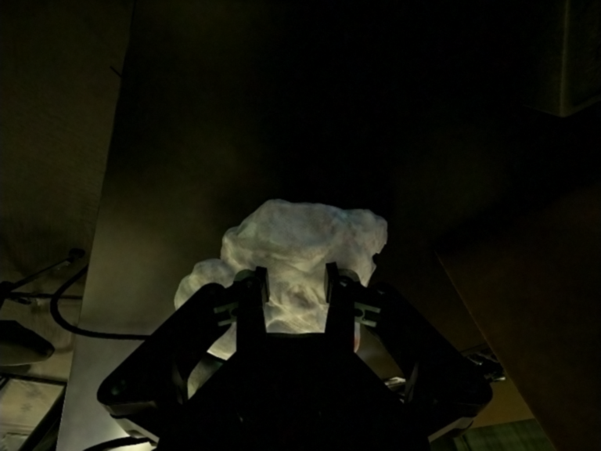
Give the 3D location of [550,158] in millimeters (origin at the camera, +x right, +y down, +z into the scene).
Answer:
(179, -48, 163)

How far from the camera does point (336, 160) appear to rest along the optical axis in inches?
6.42

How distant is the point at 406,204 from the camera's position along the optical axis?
188 millimetres

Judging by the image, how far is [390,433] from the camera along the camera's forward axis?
70 millimetres

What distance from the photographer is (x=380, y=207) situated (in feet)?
0.623

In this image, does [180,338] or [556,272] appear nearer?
[180,338]

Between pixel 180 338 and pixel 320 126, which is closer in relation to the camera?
pixel 180 338

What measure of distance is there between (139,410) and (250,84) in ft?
0.516

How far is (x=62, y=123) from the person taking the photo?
2.747 feet

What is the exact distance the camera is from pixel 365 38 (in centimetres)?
12.0

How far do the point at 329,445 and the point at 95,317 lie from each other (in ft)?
1.230

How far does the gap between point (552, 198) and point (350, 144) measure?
17.0 cm

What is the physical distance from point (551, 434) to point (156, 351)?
0.200 metres

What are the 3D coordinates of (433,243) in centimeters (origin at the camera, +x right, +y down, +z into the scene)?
(12.7, 1.7, 21.7)

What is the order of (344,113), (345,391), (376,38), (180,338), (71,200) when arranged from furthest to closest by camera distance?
(71,200) → (344,113) → (376,38) → (180,338) → (345,391)

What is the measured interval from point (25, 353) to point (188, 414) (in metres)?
1.601

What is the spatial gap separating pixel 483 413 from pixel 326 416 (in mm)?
957

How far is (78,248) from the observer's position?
49.64 inches

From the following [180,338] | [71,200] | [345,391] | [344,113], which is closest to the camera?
[345,391]

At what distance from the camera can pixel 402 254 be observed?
22.7cm

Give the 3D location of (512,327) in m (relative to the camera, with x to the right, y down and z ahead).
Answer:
(0.141, 0.068, 0.152)

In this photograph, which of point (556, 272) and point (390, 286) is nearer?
point (390, 286)

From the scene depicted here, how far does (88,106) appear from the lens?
80.2cm
